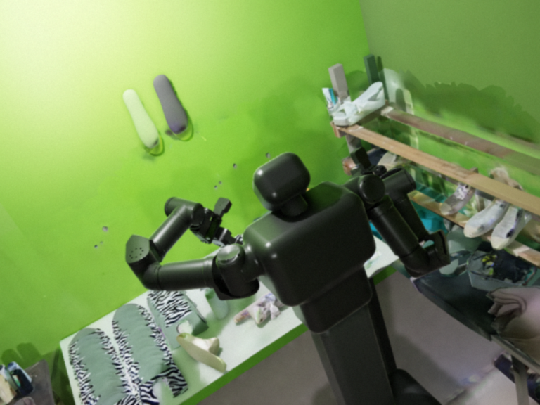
[request] farther from camera: the beige shoe near (201, 352) or pixel (325, 93)?
[reply] pixel (325, 93)
[request] Which lies at a shorter distance from the camera: the wooden shoe rack near (487, 191) or pixel (137, 333)?
[reply] the wooden shoe rack near (487, 191)
[request] Along the viewing direction, how far away is pixel (346, 216)?
[reply] 1.46 meters
[request] What distance is pixel (156, 299) from the camera at?
[reply] 2.13 meters
[request] What's the depth of pixel (316, 342) in this frame?
[reply] 1.74 meters
[request] Depth estimate for pixel (443, 244), please.
[reply] 1.67 meters
